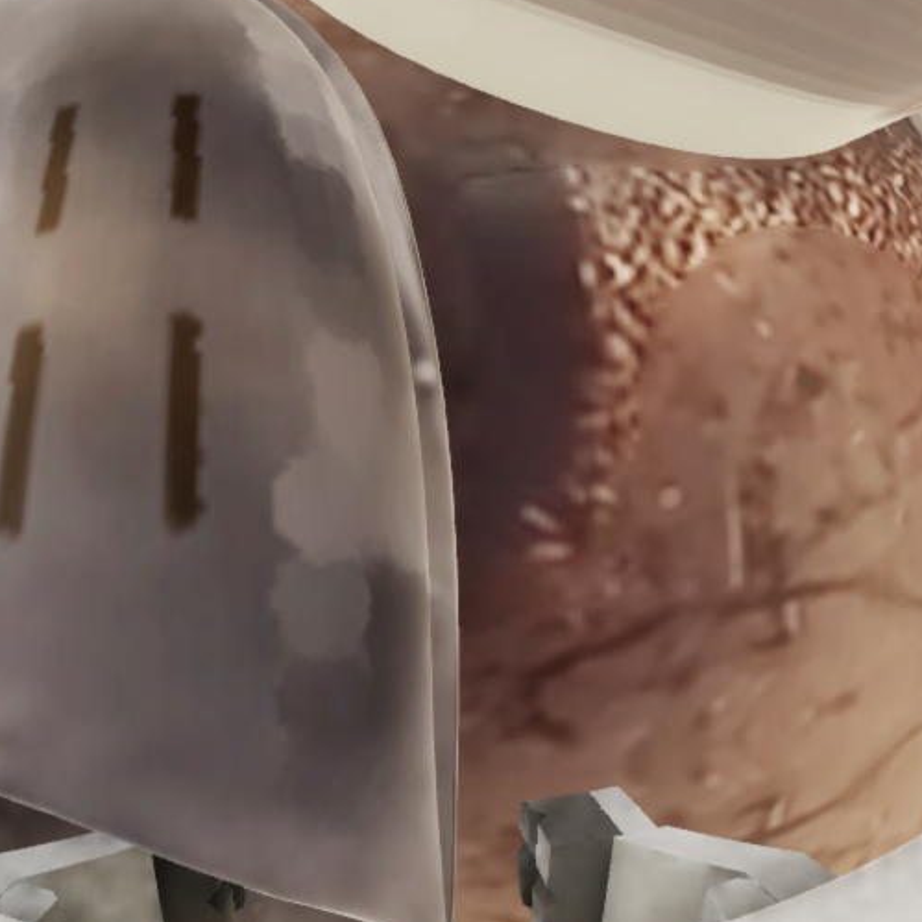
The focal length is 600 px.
### What two moves in the plane normal to the approach direction would put the TCP in line with point column 741, row 122?
right by 7.8 cm, up by 13.0 cm

### how far in front of the tool tip is point column 741, row 122, along the approach
0.5 cm

